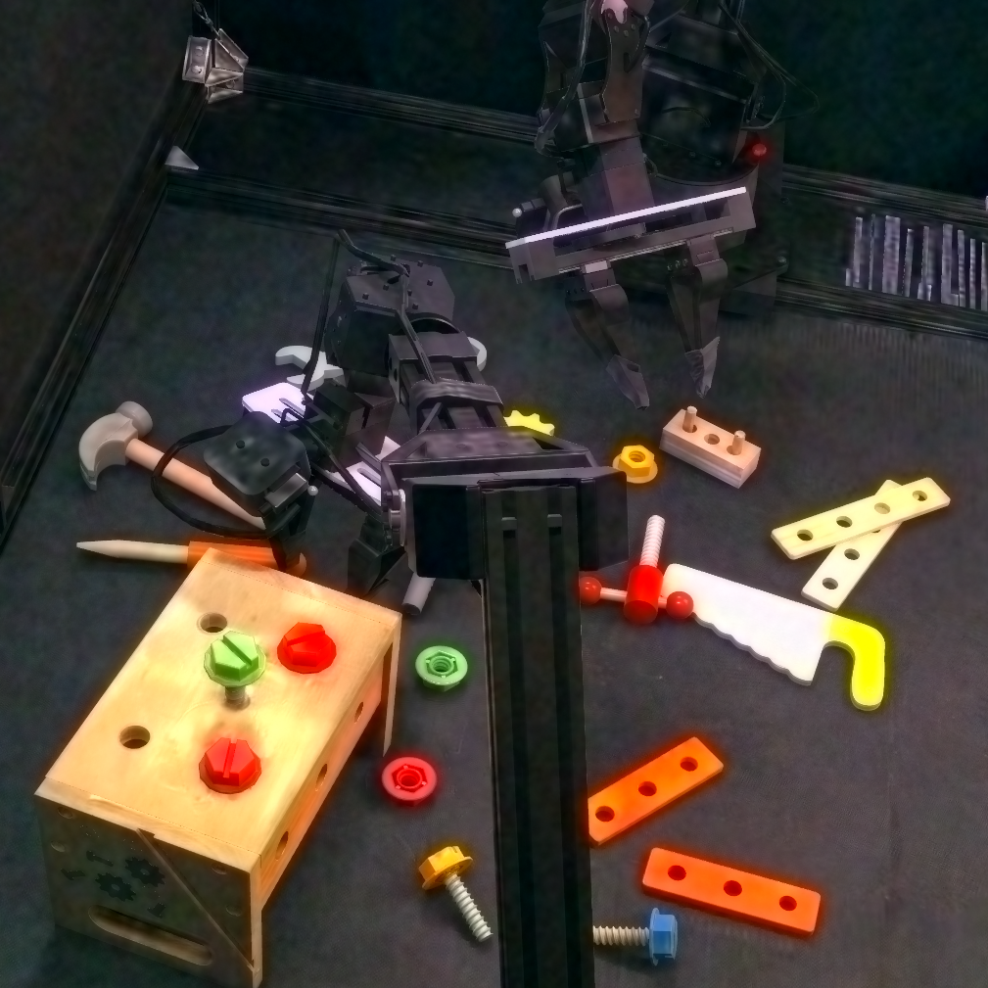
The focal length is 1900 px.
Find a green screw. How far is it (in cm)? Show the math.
Location: (238, 666)
Edge pixels: (217, 638), (251, 684)
Apparent size = √((251 − 217)² + (684 − 638)²) = 57 px
Real size ≈ 3.1 cm
Distance from the camera = focal length × real size ÷ apparent size = 1900 × 3.1 ÷ 57 = 103.3 cm
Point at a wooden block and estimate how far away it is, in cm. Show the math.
Location: (691, 442)
Edge pixels: (667, 423), (755, 467)
Apparent size = √((755 − 667)² + (467 − 423)²) = 98 px
Real size ≈ 7.5 cm
Distance from the camera = focal length × real size ÷ apparent size = 1900 × 7.5 ÷ 98 = 145.4 cm
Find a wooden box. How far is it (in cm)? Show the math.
Location: (103, 813)
Edge pixels: (115, 946), (313, 582)
Apparent size = √((313 − 115)² + (946 − 582)²) = 414 px
Real size ≈ 23.9 cm
Distance from the camera = focal length × real size ÷ apparent size = 1900 × 23.9 ÷ 414 = 109.7 cm
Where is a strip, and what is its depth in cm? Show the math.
Location: (699, 892)
Edge pixels: (646, 867), (816, 915)
Apparent size = √((816 − 646)² + (915 − 867)²) = 177 px
Real size ≈ 10.9 cm
Distance from the camera = focal length × real size ÷ apparent size = 1900 × 10.9 ÷ 177 = 117.0 cm
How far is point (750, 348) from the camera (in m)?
1.561
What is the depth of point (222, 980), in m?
1.088
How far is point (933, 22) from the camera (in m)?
1.630
